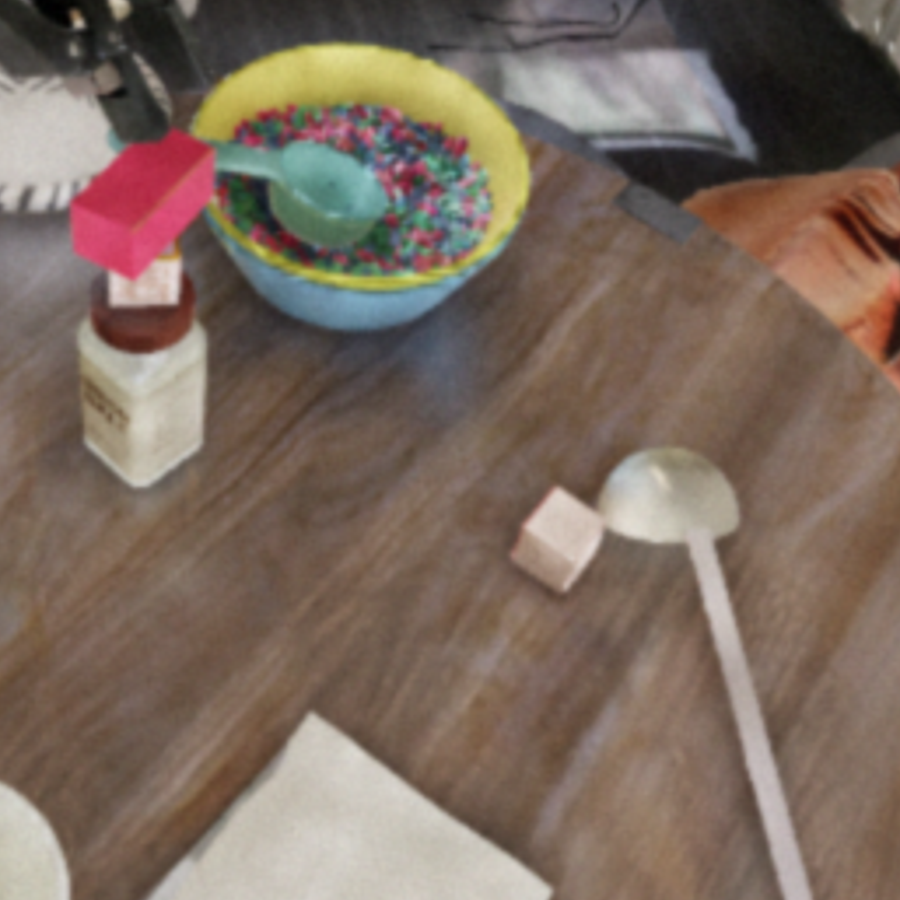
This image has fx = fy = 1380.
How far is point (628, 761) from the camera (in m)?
0.588
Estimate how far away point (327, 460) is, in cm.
66.8
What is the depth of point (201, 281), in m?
0.733
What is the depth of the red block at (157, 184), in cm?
55.4
